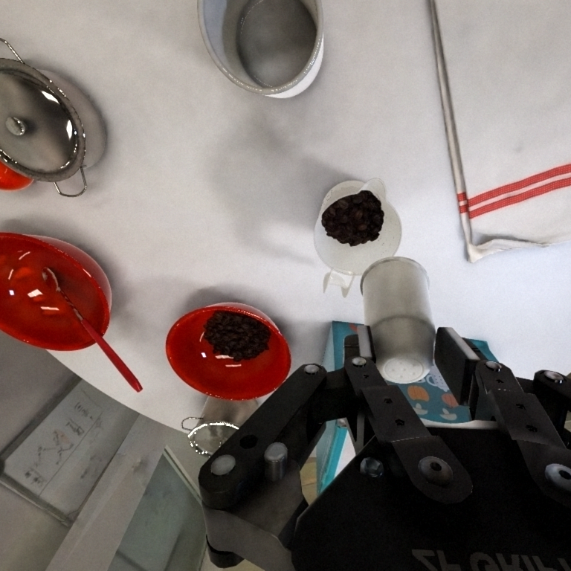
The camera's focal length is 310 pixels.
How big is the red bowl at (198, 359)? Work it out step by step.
Actual size ≈ 16.0 cm
Edges: (165, 351), (289, 351)
Apparent size = 289 − 165 = 124 px
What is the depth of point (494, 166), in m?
0.329
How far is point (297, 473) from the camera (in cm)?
8.0
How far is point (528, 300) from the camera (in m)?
0.425
